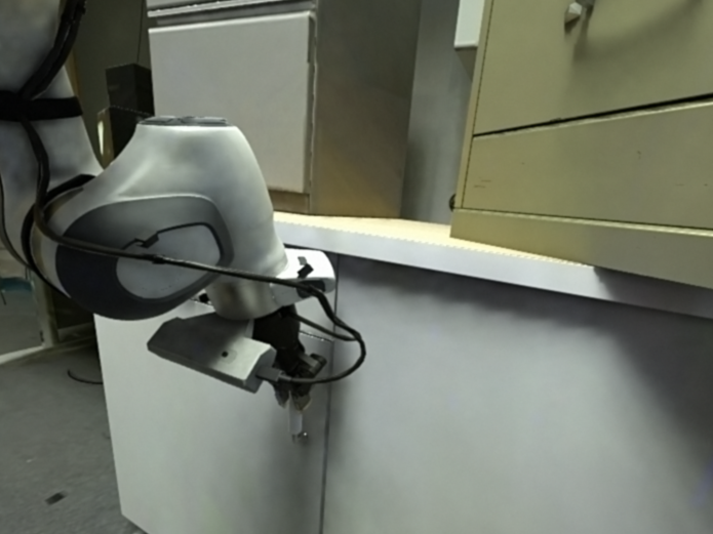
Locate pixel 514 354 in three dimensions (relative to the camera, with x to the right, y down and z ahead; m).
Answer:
(0.174, 0.098, 0.353)

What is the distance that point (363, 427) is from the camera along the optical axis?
1.535 ft

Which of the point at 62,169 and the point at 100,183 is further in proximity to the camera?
the point at 62,169

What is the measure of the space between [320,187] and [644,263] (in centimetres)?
55.5

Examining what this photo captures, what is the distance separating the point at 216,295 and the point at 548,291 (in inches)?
12.88

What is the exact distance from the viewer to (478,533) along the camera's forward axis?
0.391m

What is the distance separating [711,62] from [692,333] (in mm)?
209

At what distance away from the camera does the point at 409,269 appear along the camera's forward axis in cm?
41.0

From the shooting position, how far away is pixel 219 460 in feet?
2.107

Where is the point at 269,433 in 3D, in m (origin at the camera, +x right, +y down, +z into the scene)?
(-0.139, 0.279, 0.561)

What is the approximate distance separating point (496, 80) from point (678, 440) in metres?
0.421

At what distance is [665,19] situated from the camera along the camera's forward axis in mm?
259

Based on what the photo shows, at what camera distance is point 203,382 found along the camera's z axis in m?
0.635

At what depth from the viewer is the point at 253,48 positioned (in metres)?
0.681

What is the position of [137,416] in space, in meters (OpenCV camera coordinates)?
(-0.460, 0.332, 0.770)

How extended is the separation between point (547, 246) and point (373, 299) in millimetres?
208

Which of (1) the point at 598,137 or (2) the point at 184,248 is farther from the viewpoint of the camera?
(1) the point at 598,137

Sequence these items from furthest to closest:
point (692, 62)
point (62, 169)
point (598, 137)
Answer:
point (62, 169) → point (598, 137) → point (692, 62)

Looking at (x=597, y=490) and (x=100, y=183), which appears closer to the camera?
(x=100, y=183)

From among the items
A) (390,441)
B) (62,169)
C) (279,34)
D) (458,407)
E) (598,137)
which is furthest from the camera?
(279,34)

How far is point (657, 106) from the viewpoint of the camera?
0.851ft

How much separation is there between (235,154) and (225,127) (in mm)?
20

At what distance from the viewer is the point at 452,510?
407 millimetres
